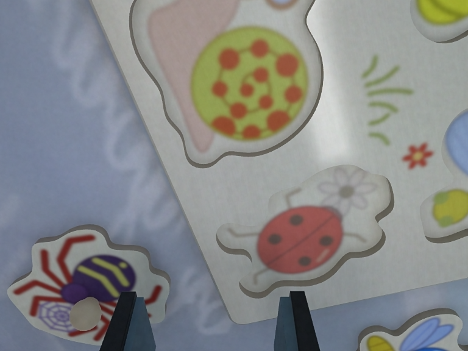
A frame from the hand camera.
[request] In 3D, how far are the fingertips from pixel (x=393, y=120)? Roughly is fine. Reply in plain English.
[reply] The fingertips are 0.08 meters from pixel (x=393, y=120).
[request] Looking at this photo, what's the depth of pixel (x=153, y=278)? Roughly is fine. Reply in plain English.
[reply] 0.15 meters or so.
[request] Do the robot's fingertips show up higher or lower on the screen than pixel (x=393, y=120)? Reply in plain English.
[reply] The robot's fingertips are lower in the photo.
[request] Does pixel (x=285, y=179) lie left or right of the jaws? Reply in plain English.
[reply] Pretty sure it's right.
